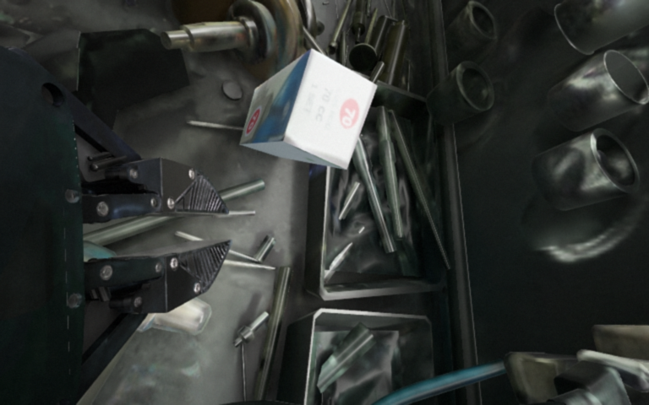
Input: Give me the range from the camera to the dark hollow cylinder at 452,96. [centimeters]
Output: About 29.6 centimeters from the camera.
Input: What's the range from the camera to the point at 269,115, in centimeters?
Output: 20.3 centimeters, roughly.
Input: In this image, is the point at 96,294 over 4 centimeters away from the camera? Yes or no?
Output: yes
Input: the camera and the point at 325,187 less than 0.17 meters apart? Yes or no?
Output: no
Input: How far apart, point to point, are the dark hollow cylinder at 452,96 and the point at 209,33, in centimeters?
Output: Approximately 23.8 centimeters.
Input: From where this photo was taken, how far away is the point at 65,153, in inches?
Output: Looks like 2.5 inches.
